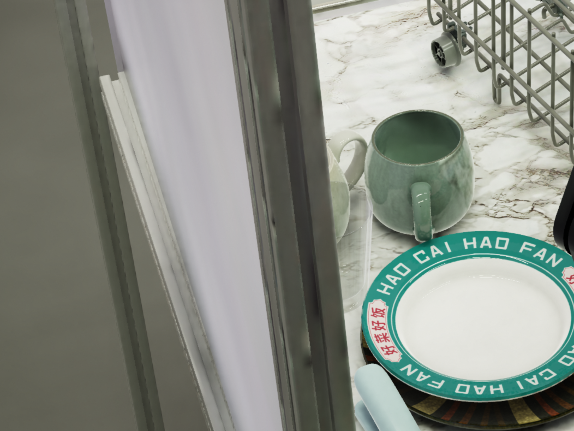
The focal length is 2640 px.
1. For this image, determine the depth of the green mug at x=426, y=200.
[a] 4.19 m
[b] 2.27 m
b
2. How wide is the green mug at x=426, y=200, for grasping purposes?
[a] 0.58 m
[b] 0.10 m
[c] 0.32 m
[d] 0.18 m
b
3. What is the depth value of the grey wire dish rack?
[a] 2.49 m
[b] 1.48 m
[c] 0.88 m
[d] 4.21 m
a
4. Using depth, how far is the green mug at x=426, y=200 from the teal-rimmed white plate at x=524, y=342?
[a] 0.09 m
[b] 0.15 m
b
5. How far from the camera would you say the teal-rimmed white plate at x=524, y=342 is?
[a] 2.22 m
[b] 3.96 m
a
